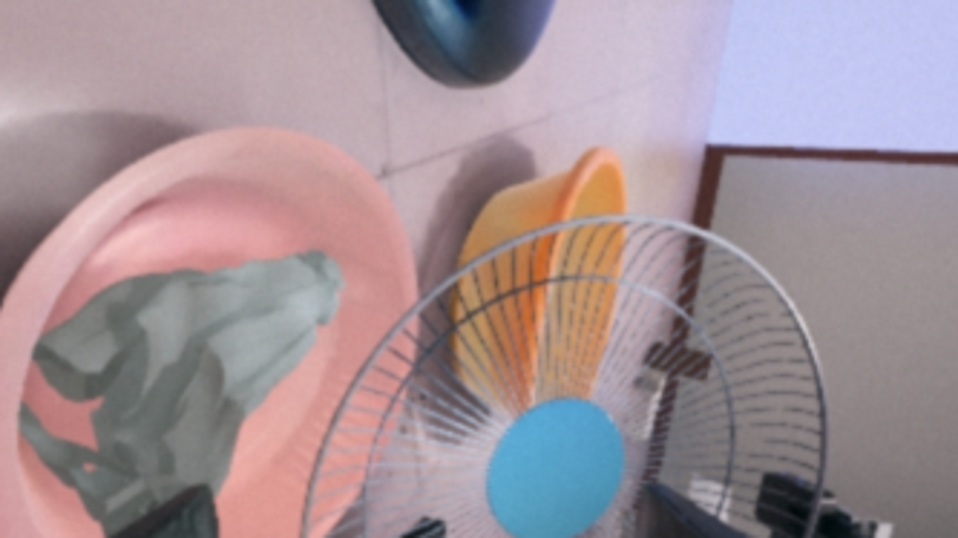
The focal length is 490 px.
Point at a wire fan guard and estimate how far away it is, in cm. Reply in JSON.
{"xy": [548, 461], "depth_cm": 33.2}
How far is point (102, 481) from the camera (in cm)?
25.3
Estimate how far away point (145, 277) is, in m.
0.24
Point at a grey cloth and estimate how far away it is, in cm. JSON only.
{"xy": [197, 378], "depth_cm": 24.7}
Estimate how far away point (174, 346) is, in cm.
24.3
